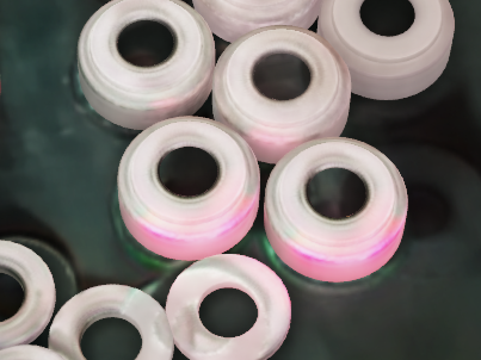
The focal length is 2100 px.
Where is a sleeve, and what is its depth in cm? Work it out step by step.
Location: (192, 85)
Edge pixels: (77, 61), (214, 61)
Size in the image = 214 - 77 = 137 px
Real size ≈ 6.7 cm
Depth = focal length * real size / size in the image = 2100 * 6.7 / 137 = 102.7 cm
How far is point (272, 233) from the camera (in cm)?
100.1
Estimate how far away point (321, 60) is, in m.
1.03
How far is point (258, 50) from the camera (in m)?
1.03
